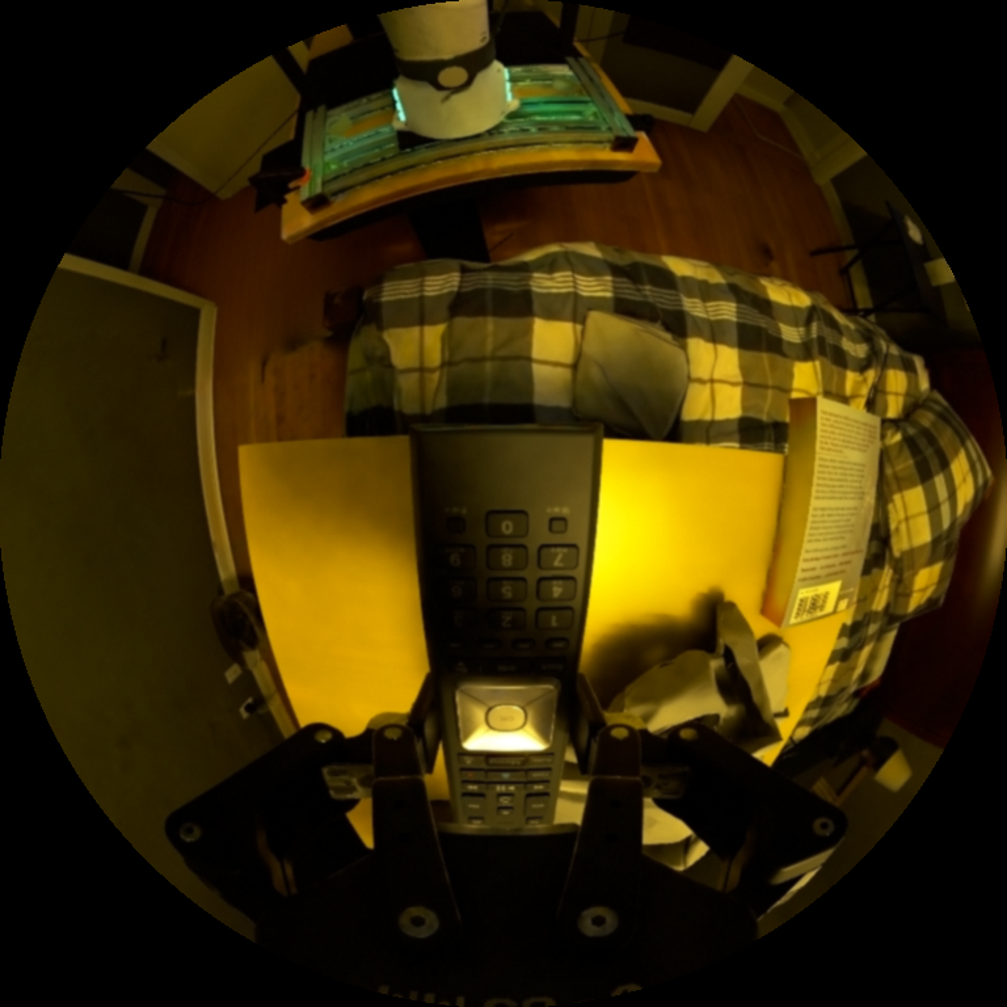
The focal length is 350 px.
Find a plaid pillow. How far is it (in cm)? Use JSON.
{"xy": [894, 456], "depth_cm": 50.3}
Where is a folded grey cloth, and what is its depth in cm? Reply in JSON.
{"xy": [609, 382], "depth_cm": 56.1}
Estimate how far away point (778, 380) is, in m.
0.553
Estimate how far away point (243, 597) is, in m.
1.132
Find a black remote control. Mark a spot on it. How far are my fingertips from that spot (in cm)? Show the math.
Where the fingertips would meet: at (505, 690), depth ≈ 12.3 cm
Black remote control: at (481, 534), depth ≈ 9.0 cm
Ahead = object depth - fingertip depth = 9.0 - 12.3 = -3.3 cm
Right of the fingertips ≈ -0.6 cm
Down from the fingertips ≈ -6.5 cm
Total distance = √(ahead² + right² + down²) = √((-3.3)² + (-0.6)² + (-6.5)²) = 7.3 cm
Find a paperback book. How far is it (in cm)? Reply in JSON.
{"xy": [812, 543], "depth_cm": 17.8}
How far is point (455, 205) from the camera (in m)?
0.948
